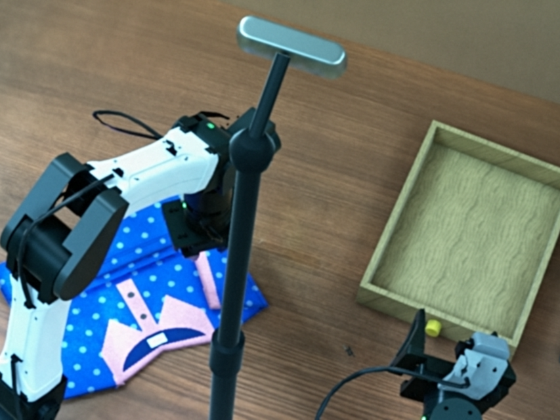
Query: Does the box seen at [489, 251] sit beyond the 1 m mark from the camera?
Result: yes
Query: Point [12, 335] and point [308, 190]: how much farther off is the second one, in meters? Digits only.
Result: 0.45
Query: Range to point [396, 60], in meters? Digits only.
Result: 2.42
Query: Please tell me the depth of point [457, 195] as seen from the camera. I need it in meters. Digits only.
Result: 2.30
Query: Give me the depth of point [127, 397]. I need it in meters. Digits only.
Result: 2.09
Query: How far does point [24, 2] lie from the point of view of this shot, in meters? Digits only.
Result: 2.42
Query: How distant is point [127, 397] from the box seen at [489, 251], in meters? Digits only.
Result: 0.53
